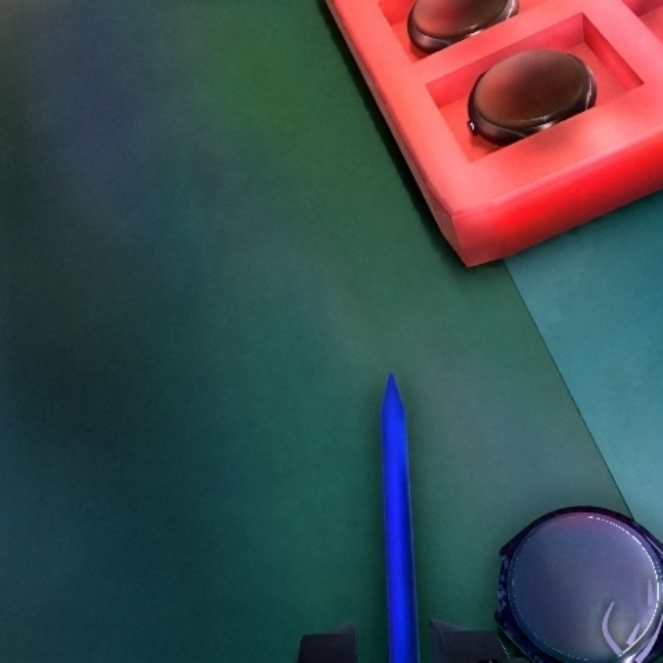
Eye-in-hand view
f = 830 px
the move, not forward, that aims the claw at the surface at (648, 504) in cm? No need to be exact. Shift 8cm right and 3cm up.
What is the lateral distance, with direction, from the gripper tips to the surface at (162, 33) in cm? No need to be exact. It's 12cm left.
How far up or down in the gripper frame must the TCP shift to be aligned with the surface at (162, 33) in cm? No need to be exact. Should be 26cm up.
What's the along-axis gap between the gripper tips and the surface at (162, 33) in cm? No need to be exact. Still 24cm.
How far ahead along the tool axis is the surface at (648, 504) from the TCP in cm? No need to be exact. 2cm in the pointing direction.
